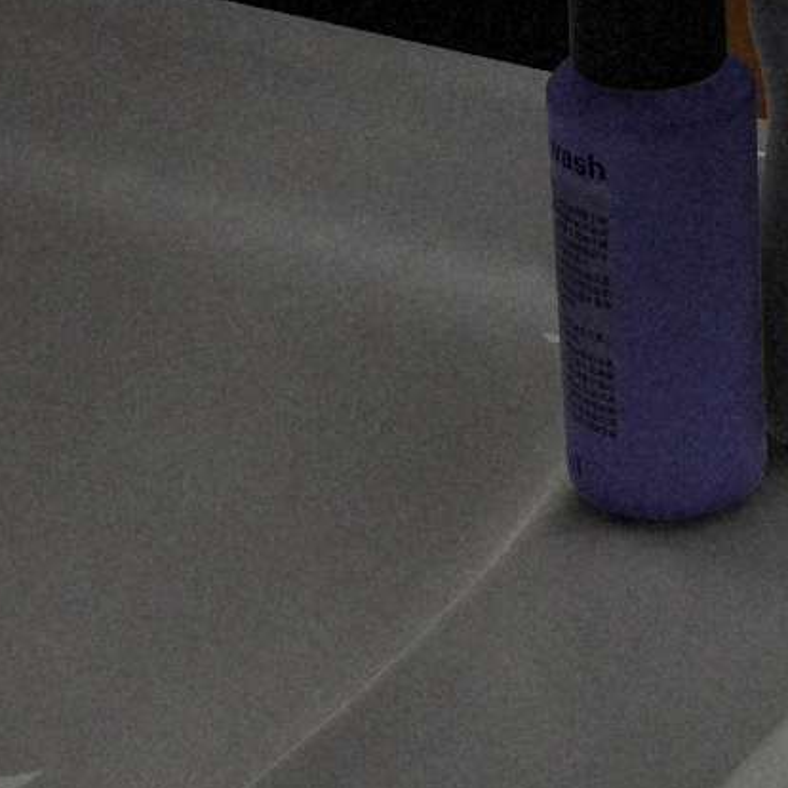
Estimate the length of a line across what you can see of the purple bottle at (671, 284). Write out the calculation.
Real size ≈ 4.2 cm
Endpoints: (555, 290), (761, 280)
Apparent size = sqrt((761 - 555)^2 + (290 - 280)^2) = 206 px
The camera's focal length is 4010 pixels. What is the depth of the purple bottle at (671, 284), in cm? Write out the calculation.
Depth = focal length * real size / apparent size = 4010 * 4.2 / 206 = 81.8 cm
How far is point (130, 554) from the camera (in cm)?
95.8
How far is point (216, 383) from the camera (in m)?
0.960
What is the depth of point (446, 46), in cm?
147.3
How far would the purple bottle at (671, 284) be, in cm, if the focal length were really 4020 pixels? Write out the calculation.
Depth = focal length * real size / apparent size = 4020 * 4.2 / 206 = 82.0 cm
